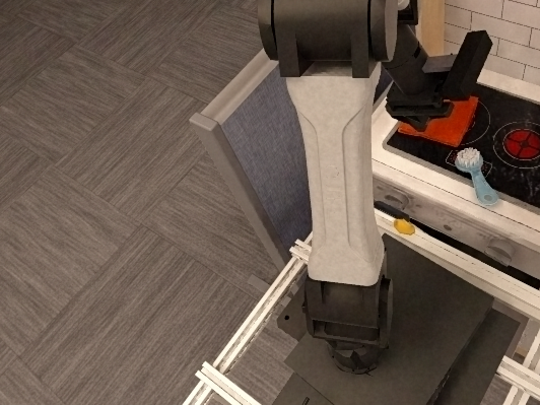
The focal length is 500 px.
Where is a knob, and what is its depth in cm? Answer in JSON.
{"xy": [499, 251], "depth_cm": 74.9}
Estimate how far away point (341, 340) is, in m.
0.509
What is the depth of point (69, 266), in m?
1.593
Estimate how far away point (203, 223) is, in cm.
159.3
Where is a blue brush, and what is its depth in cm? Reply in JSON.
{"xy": [470, 157], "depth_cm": 75.0}
